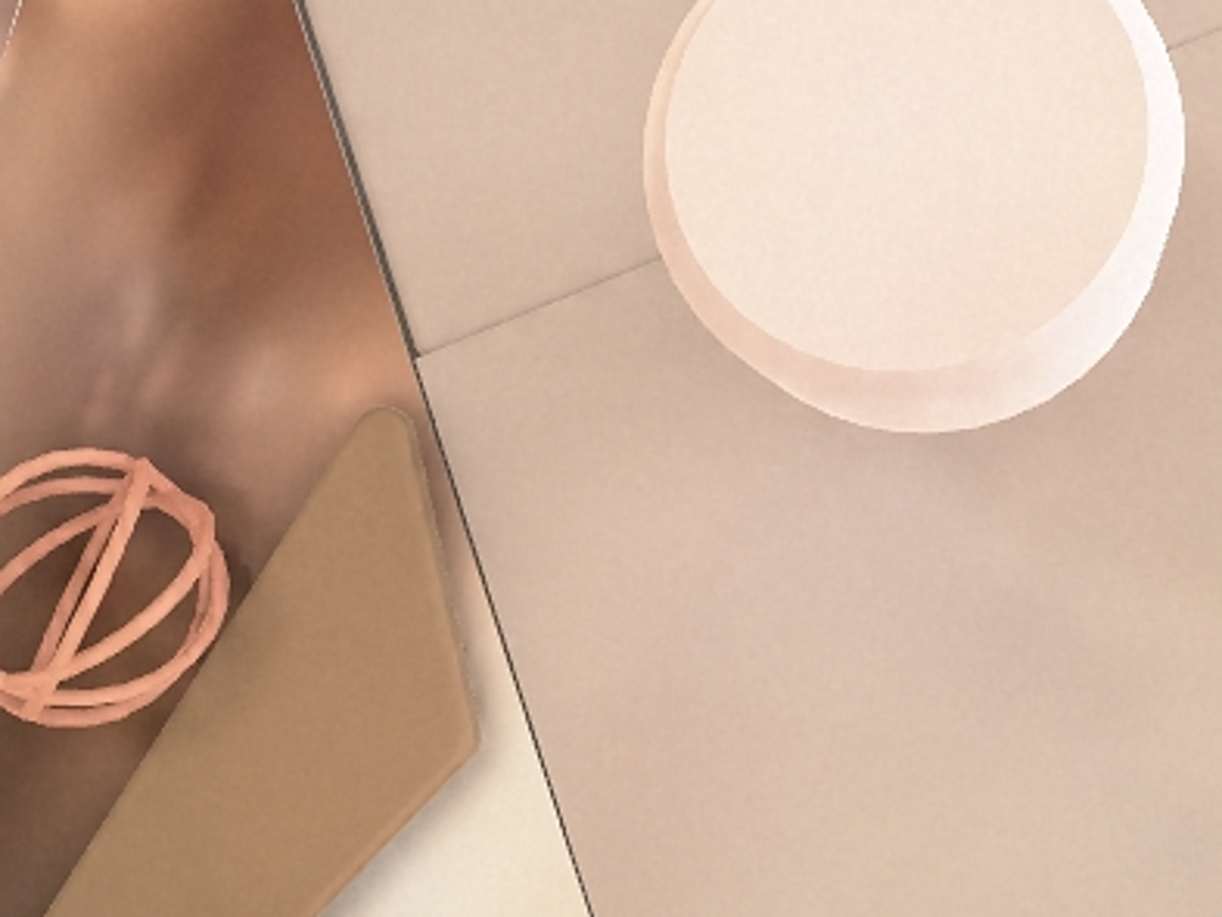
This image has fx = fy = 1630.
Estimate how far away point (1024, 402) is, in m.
0.238
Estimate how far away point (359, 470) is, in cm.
32.2
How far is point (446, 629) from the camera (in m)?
0.314
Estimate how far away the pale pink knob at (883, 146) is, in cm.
22.3
